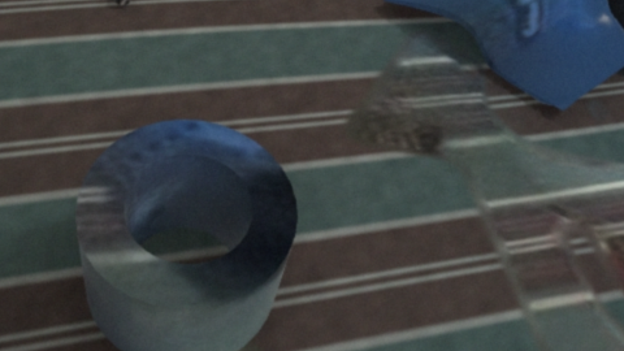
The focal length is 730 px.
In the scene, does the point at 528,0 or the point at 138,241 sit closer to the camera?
the point at 138,241

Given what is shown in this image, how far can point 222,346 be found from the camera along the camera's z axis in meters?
0.23

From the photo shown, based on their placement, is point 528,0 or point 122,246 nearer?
point 122,246

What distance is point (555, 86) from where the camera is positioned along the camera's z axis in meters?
0.34

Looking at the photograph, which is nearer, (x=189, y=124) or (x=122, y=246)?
(x=122, y=246)

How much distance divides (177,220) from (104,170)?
47 mm

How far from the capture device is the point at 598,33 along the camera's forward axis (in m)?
0.34

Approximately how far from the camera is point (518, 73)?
0.34 m

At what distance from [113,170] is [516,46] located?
204 millimetres

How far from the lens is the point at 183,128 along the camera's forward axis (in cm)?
23.9

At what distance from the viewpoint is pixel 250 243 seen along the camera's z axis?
21.9 cm

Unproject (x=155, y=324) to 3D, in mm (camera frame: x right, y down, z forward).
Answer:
(-45, 43, 213)

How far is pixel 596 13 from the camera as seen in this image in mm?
344

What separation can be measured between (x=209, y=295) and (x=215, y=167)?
0.05 metres

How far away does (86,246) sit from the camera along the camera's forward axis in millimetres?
210

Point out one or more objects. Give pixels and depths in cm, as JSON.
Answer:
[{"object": "blue bent sheet", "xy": [544, 27], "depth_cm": 34.0}, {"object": "blue tape roll", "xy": [196, 156], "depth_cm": 23.5}]

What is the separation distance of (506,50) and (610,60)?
0.158 feet

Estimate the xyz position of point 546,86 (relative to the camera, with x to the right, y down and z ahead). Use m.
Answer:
(0.109, -0.041, 0.335)
